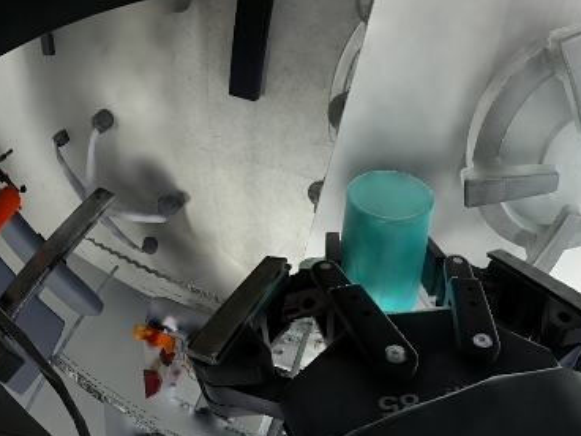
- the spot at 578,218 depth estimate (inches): 4.0
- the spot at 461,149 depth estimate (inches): 5.0
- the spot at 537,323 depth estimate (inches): 3.6
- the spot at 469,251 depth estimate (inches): 6.8
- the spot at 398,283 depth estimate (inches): 5.1
